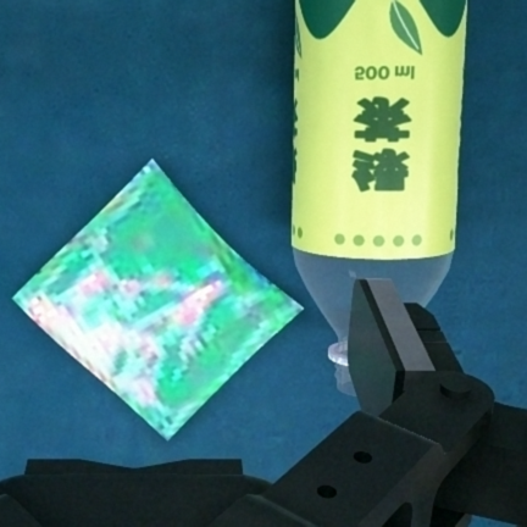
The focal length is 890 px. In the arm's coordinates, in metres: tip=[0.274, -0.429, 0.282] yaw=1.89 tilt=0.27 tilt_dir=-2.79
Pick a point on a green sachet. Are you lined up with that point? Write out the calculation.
Green sachet: at (100, 294)
Spot straight below the gripper: (165, 195)
Error right in the picture ≈ -0.030 m
Error up in the picture ≈ -0.046 m
Picture right, in the arm's axes = (cos(yaw), sin(yaw)) = (cos(1.89), sin(1.89)) = (-0.314, 0.949)
Picture up, in the arm's axes = (-sin(yaw), cos(yaw)) = (-0.949, -0.314)
Move = error right * picture right + error up * picture up = -0.030 * (-0.314, 0.949) + (-0.046) * (-0.949, -0.314) = (0.053, -0.014) m
New position = tip + move = (0.274, -0.429) + (0.053, -0.014) = (0.327, -0.443) m
Length of the move = sqrt(0.053^2 + (-0.014)^2) = 0.055 m
Lined up (within 0.02 m)? 0.055 >= 0.02, so no
